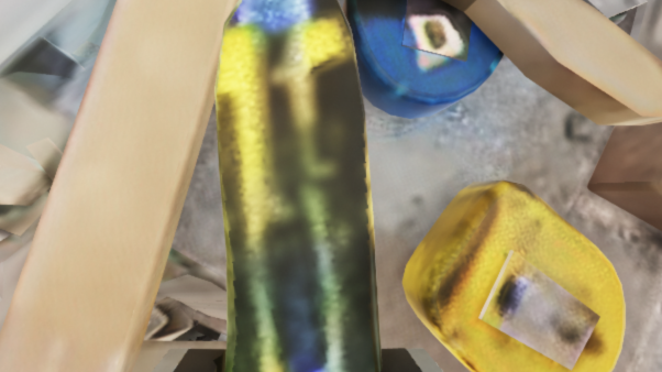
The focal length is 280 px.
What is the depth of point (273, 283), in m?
0.066
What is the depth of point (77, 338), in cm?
10.2
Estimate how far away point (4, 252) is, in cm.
14.1
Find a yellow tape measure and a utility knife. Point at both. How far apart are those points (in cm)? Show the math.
Yellow tape measure: at (505, 294), depth ~ 10.2 cm
Utility knife: at (326, 358), depth ~ 6.4 cm
Gap in the image plane ~ 6.9 cm
Depth gap = 10.2 - 6.4 = 3.8 cm
Distance = sqrt(gap in the image plane**2 + depth gap**2) = sqrt(6.9**2 + 3.8**2) = 7.9 cm
